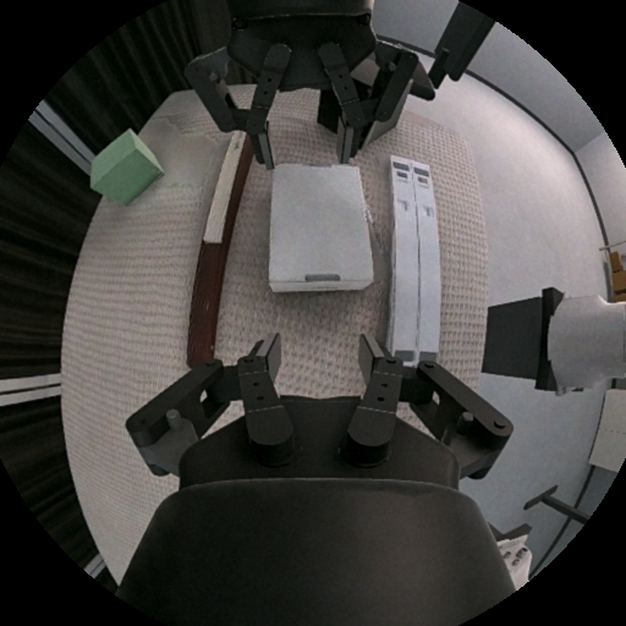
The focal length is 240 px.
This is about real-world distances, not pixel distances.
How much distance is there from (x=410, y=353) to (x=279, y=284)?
147mm

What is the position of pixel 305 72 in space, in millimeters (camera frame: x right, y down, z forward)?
(-5, -138, 86)

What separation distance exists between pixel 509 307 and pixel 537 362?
0.417ft

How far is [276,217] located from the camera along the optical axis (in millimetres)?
206

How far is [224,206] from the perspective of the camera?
8.96 inches

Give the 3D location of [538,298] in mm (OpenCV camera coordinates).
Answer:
(383, -24, 273)

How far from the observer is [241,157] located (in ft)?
0.77

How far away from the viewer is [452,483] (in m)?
0.04

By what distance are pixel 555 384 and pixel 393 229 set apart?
0.38 metres

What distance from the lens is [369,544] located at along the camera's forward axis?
0.02 meters

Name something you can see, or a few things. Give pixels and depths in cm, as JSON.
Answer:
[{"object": "dark red folding fan", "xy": [220, 203], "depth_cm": 22.7}, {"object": "green block", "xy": [119, 162], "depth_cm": 17.1}, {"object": "long white slab", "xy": [413, 298], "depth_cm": 23.4}, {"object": "white box", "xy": [306, 253], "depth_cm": 20.5}]

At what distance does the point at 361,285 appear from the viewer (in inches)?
8.81

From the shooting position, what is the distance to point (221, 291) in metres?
0.23

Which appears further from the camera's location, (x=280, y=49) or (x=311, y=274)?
(x=311, y=274)

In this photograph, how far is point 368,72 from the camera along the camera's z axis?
0.572ft

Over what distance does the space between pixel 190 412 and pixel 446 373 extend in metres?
0.11

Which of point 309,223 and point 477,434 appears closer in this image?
point 477,434

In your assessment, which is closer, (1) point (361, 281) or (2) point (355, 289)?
(1) point (361, 281)
